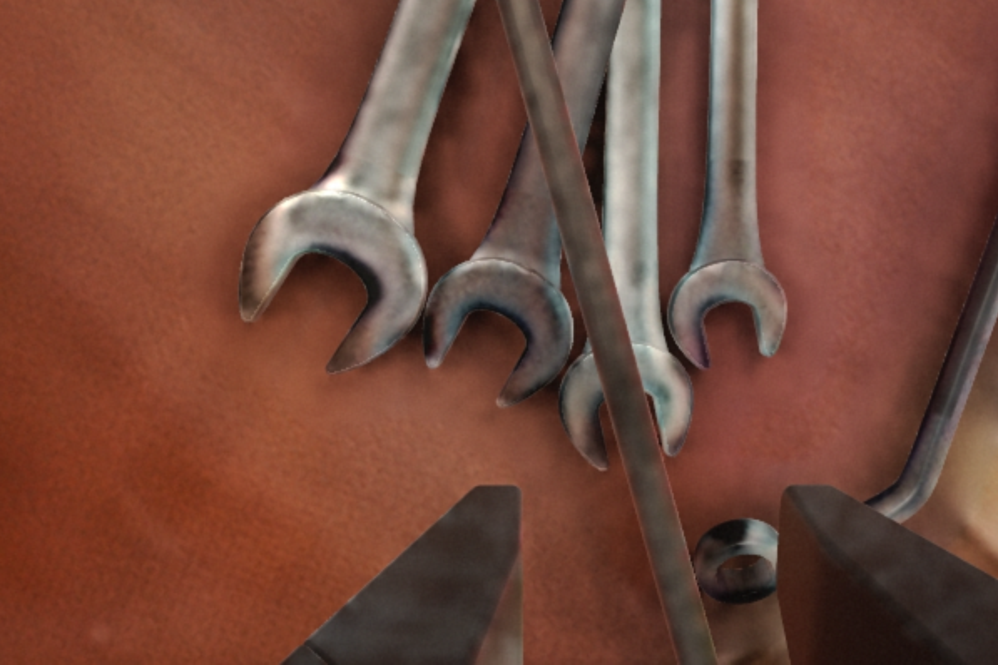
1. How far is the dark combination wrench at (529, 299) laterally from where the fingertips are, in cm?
Something like 1.0 cm to the left.
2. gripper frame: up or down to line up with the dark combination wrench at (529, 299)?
In the end effector's frame, pointing straight at the dark combination wrench at (529, 299) requires the gripper to move down.
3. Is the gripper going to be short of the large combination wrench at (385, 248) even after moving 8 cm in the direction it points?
yes
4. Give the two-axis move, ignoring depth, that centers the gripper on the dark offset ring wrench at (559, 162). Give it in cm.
Roughly 0.6 cm to the left and 1.2 cm up.
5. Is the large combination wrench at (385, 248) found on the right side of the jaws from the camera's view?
no
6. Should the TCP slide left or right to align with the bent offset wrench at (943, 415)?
Right, I think.
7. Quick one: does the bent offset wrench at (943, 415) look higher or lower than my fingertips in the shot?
In the shot, the bent offset wrench at (943, 415) appears higher than the fingertips.
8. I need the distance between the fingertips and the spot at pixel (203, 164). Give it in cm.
Close to 13.0 cm.
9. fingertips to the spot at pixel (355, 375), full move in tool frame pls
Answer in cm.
Measured from the fingertips in the gripper's frame, the spot at pixel (355, 375) lies 3.9 cm to the left, 2.7 cm down and 10.1 cm forward.
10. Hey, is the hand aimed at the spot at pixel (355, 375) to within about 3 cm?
no
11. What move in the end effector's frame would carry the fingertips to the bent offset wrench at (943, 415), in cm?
In the gripper's frame, the offset from the fingertips to the bent offset wrench at (943, 415) is 5.7 cm to the right, 3.0 cm down and 9.1 cm forward.
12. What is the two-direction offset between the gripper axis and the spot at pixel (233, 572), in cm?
Slide 6.0 cm to the left and 5.9 cm down.
